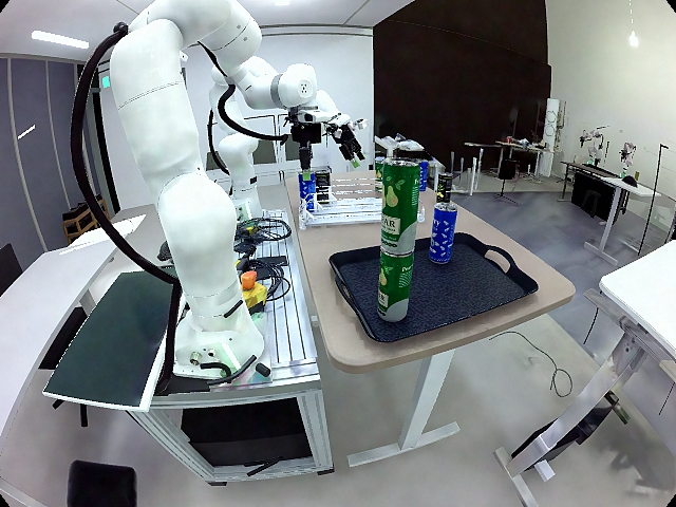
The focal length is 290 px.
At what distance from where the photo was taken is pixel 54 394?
34.9 cm

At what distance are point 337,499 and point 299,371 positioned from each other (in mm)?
780

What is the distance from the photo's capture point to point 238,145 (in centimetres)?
102.7

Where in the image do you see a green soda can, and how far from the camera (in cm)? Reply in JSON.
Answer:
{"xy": [398, 297], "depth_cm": 44.2}

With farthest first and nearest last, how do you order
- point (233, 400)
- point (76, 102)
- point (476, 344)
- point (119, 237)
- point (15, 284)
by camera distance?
point (476, 344) → point (15, 284) → point (233, 400) → point (119, 237) → point (76, 102)

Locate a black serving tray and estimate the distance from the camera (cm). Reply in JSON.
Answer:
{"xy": [438, 302], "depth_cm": 51.0}

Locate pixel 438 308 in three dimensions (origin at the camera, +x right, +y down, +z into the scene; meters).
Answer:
(0.185, 0.101, 0.494)

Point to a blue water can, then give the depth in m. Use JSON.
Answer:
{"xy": [443, 231], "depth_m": 0.589}

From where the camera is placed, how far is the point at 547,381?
120.5cm

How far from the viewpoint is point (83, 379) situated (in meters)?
0.41

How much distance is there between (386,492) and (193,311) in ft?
3.39

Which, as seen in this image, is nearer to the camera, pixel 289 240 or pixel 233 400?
pixel 233 400

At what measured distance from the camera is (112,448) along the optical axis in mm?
868

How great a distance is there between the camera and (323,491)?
33.98 inches

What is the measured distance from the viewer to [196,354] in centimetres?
49.6

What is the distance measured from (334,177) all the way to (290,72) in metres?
0.74

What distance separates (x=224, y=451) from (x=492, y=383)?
1.32 metres

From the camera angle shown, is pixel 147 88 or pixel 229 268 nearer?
pixel 147 88

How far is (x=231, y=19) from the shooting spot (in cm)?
37.3

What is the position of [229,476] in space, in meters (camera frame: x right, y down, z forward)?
(-0.394, 0.814, 0.765)
